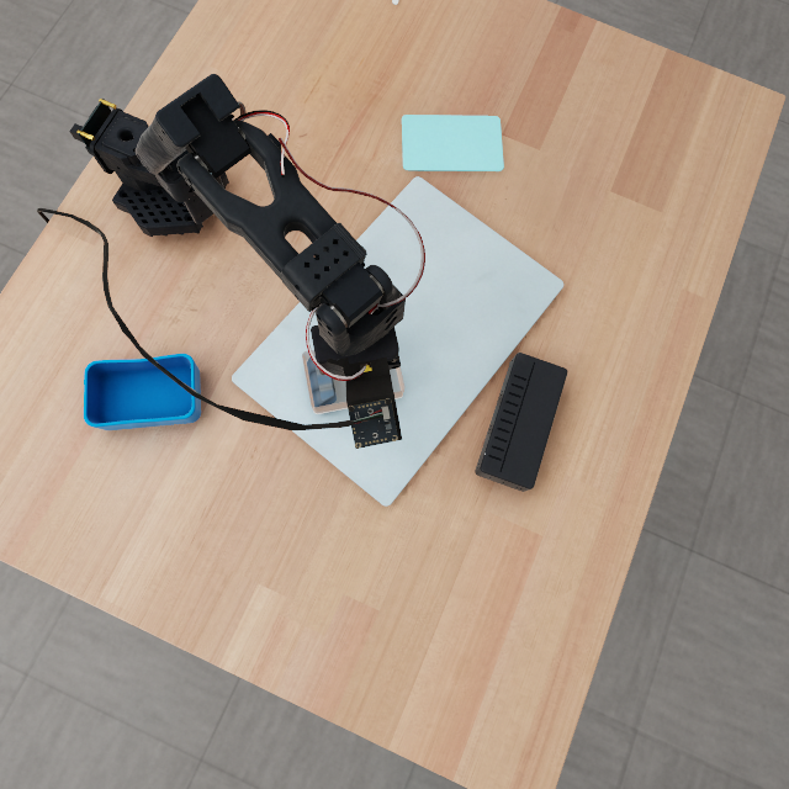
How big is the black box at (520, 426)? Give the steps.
Actual size ≈ 12.4 cm
Edge pixels: (502, 484), (542, 360)
Size in the image = √((542 - 502)² + (484 - 360)²) = 130 px
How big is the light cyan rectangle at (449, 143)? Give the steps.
Actual size ≈ 11.0 cm
Edge pixels: (401, 143), (501, 143)
Size in the image = 501 - 401 = 100 px
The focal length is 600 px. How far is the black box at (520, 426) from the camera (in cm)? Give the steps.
Distance = focal length · actual size / size in the image = 600 · 12.4 / 130 = 57.2 cm
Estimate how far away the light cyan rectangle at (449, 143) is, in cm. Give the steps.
Distance = focal length · actual size / size in the image = 600 · 11.0 / 100 = 66.0 cm
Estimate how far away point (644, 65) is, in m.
0.700
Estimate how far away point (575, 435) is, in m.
0.589
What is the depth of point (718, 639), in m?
1.267
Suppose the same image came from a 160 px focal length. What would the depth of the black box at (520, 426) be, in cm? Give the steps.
Distance = focal length · actual size / size in the image = 160 · 12.4 / 130 = 15.3 cm
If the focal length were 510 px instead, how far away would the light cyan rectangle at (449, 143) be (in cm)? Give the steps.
Distance = focal length · actual size / size in the image = 510 · 11.0 / 100 = 56.1 cm
